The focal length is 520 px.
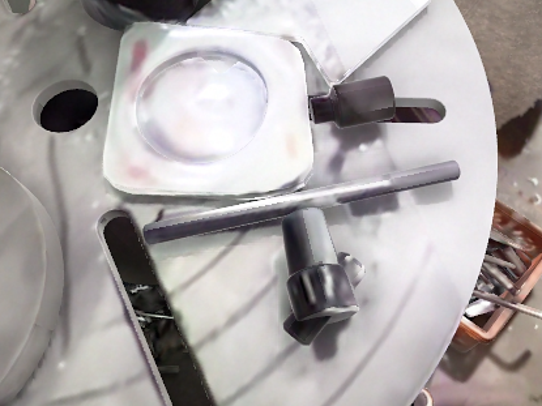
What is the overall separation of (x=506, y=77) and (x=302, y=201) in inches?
26.68

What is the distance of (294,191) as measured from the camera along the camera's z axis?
18.7 cm

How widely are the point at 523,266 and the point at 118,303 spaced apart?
48.7cm

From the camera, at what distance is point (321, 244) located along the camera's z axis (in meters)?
0.158

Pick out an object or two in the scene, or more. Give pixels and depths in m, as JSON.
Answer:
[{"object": "long metal rod", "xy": [187, 230], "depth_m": 0.175}, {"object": "square plastic dish", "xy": [239, 122], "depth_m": 0.198}, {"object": "dark grey stepped cylinder", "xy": [327, 294], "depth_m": 0.149}]

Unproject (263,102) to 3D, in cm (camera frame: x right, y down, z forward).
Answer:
(-0.3, -3.8, 20.1)

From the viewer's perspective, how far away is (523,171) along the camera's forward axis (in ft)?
2.207

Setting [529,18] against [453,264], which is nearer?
[453,264]

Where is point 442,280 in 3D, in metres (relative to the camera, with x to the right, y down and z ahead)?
(0.057, 0.026, 0.170)

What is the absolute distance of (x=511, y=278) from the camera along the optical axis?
1.869 ft

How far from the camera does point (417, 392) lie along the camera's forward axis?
15.7 cm

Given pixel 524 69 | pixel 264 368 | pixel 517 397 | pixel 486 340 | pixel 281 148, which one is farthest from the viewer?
pixel 524 69

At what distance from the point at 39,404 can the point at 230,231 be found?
7.6 cm

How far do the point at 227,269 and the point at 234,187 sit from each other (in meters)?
0.028

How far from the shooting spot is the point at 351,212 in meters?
0.183

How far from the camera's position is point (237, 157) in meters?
0.188

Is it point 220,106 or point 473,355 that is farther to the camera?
point 473,355

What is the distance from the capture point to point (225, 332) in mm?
169
